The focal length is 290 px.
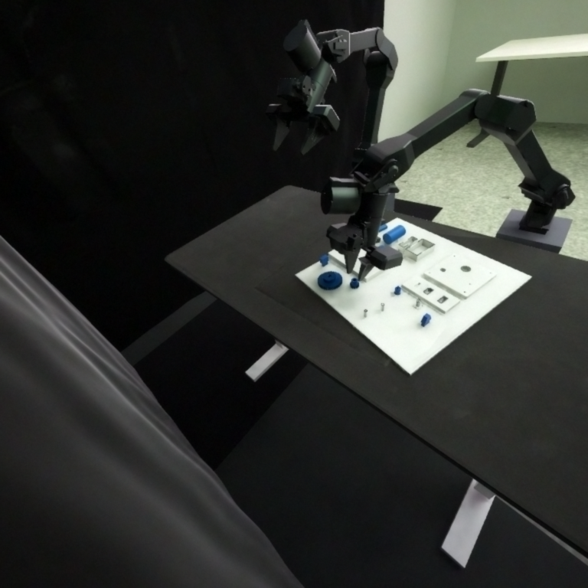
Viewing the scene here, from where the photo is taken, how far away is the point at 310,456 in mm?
1144

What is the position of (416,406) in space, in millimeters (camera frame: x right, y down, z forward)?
(207, 190, 493)

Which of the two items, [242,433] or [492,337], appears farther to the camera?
[242,433]

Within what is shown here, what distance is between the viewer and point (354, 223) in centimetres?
61.3

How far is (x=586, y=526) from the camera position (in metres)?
0.36

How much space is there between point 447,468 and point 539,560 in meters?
0.30

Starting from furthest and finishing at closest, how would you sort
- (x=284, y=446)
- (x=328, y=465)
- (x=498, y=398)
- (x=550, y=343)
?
(x=284, y=446), (x=328, y=465), (x=550, y=343), (x=498, y=398)

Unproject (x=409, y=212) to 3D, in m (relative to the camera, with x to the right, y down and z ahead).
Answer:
(0.894, -0.633, 2.262)

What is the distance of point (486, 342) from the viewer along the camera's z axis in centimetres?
55.6

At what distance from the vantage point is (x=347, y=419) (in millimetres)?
1223

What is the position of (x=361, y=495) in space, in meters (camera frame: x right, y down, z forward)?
(0.239, 0.711, 1.027)

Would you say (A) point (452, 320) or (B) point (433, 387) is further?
(A) point (452, 320)

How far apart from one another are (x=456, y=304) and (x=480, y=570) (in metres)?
0.84

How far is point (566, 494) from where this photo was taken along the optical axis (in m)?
0.38

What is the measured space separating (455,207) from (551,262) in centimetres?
176.9

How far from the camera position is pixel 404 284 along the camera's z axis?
0.68 metres

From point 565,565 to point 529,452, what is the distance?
81.1 cm

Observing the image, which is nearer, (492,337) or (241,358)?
(492,337)

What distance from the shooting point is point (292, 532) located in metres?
0.98

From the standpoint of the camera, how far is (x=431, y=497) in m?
0.99

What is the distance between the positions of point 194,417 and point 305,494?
592 mm

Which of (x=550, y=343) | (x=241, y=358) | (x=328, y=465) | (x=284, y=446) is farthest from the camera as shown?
(x=241, y=358)

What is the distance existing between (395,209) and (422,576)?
214.8cm
